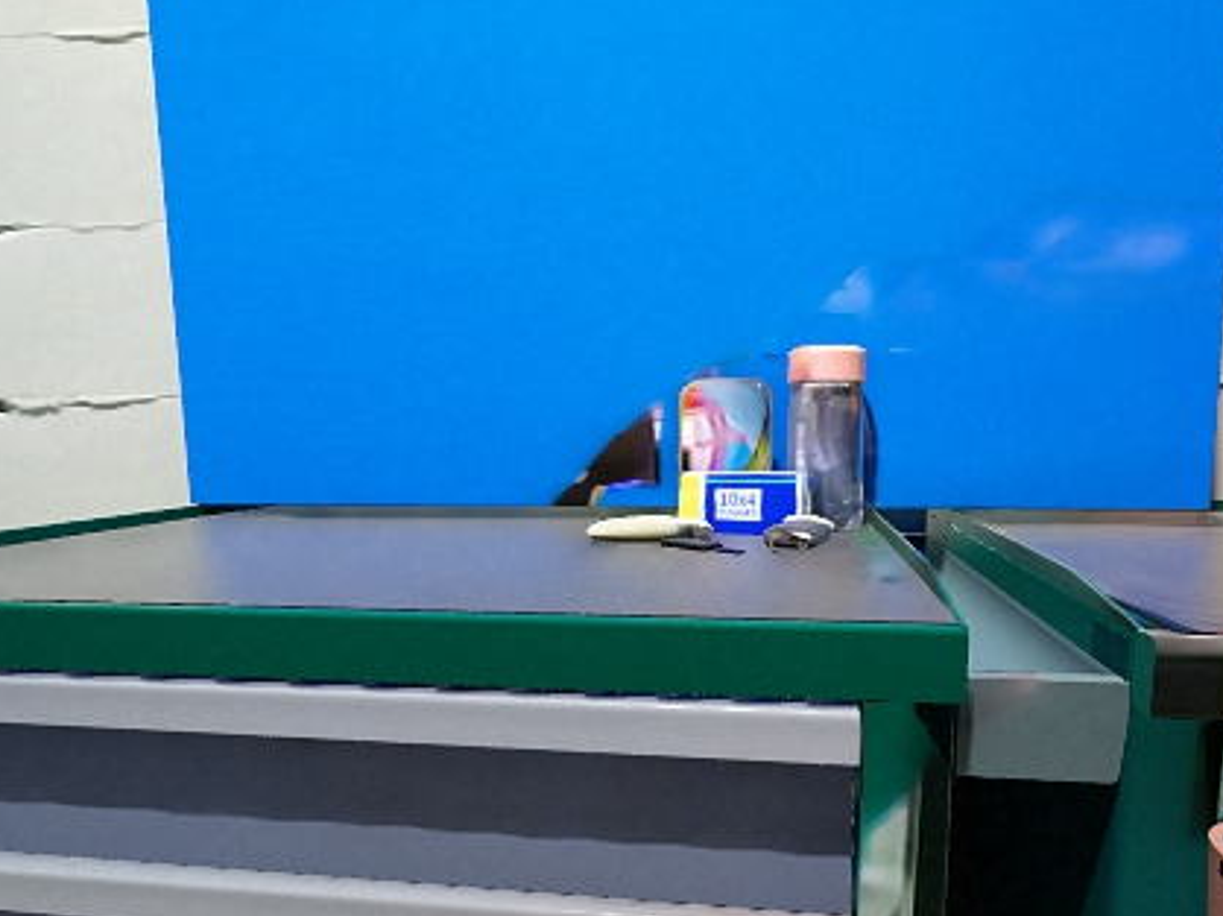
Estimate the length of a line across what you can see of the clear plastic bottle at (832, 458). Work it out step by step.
Real span ≈ 6.3 cm
Opposite edges: (787, 458), (863, 458)
Span in pixels = 863 - 787 = 76 px
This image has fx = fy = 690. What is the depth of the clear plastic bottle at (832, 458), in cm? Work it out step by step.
Distance = focal length * real span / span in pixels = 690 * 6.3 / 76 = 57.2 cm
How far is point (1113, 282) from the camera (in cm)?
59.6
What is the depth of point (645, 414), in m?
0.65
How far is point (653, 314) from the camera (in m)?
0.64
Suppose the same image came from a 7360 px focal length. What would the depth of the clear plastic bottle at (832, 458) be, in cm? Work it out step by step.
Distance = focal length * real span / span in pixels = 7360 * 6.3 / 76 = 610.1 cm
